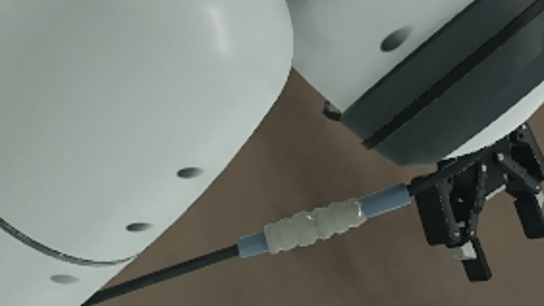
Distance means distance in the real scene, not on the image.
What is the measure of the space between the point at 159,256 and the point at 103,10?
0.577 meters

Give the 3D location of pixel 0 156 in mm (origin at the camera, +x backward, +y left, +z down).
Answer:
(-357, 90, 1)

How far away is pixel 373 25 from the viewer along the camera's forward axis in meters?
0.387

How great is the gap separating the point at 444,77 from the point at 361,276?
0.620 m

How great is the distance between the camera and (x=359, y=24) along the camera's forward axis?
0.389 metres

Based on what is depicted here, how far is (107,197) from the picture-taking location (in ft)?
1.190

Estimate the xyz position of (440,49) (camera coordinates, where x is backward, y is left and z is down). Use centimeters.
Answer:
(-38.1, -5.9, -3.6)

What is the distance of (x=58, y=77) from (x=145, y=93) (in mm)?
28

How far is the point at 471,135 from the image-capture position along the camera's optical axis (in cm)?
39.9

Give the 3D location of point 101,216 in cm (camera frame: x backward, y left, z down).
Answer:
(-36.8, 5.9, 2.2)

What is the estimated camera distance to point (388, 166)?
1.070 metres

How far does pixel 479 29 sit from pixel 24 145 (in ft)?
0.528

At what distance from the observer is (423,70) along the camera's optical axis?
0.384 meters

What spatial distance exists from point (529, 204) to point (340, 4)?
2.001 ft

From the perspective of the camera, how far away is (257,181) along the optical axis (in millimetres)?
985

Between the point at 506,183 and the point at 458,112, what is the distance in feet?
1.839

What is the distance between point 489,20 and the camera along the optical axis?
0.380 metres

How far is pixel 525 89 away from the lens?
1.284ft
